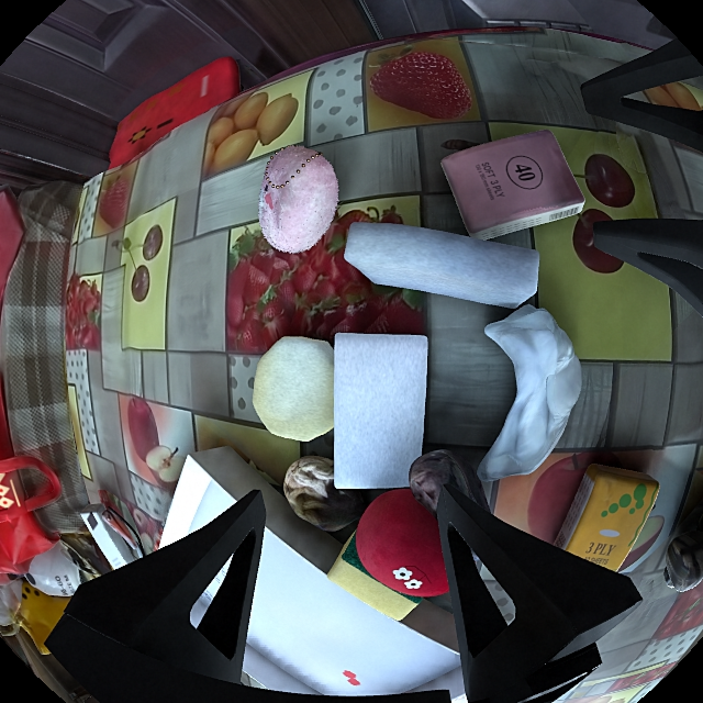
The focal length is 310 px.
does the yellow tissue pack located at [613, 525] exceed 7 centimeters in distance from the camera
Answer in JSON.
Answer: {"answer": true}
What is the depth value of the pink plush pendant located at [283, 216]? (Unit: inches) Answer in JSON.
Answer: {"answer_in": 6.4}
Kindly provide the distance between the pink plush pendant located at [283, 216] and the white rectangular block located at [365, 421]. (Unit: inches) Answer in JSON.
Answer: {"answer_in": 4.8}
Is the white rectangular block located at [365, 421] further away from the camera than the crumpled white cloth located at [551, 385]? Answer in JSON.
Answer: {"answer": true}
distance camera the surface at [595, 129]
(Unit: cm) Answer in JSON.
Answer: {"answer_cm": 13.0}
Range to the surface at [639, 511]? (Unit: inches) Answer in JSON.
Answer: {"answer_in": 4.4}
